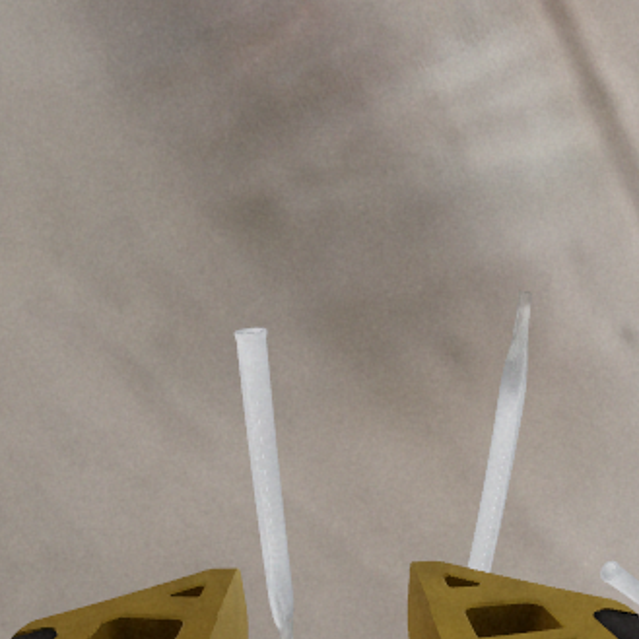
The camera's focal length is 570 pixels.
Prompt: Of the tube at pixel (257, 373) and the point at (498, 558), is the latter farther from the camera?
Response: yes

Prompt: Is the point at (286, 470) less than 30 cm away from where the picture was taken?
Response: yes

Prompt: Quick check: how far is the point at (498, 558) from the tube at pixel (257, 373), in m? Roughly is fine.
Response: Close to 0.09 m.

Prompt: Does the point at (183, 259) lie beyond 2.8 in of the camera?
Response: yes

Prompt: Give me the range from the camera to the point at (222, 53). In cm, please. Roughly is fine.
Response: 12 cm, roughly.

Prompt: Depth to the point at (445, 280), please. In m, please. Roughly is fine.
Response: Approximately 0.14 m.

